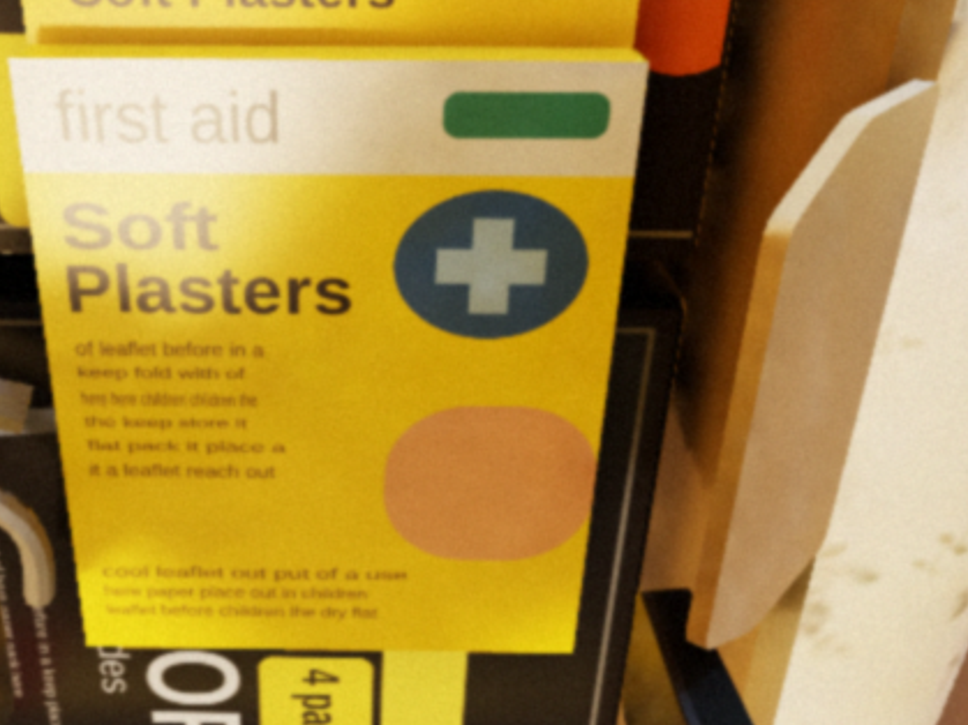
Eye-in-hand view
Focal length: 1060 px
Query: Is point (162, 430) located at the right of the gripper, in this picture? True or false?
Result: False
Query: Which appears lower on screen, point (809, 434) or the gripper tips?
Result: The gripper tips
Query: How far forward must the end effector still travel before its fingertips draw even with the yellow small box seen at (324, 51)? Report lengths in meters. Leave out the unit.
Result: 0.010
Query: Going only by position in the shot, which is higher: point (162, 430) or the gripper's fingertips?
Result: Point (162, 430)
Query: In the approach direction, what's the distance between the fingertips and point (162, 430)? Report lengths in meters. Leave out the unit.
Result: 0.006
